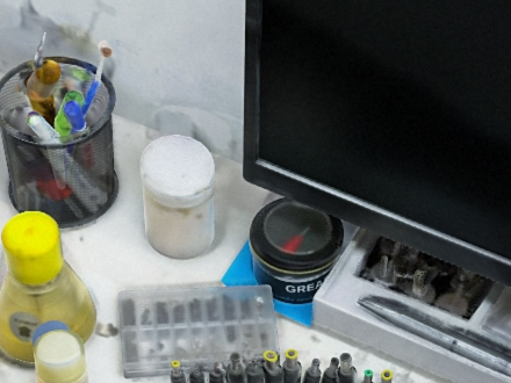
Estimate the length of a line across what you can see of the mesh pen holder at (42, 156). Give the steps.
Actual size ≈ 8.2 cm
Edge pixels: (1, 132), (112, 128)
Size in the image = sqrt((112 - 1)^2 + (132 - 128)^2) = 111 px
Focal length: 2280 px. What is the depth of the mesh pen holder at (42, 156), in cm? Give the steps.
Distance = focal length * actual size / size in the image = 2280 * 8.2 / 111 = 168.4 cm
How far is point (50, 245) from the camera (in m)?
1.57
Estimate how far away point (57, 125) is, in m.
1.67
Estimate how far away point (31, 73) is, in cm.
168.8
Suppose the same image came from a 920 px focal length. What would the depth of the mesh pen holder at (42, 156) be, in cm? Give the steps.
Distance = focal length * actual size / size in the image = 920 * 8.2 / 111 = 68.0 cm
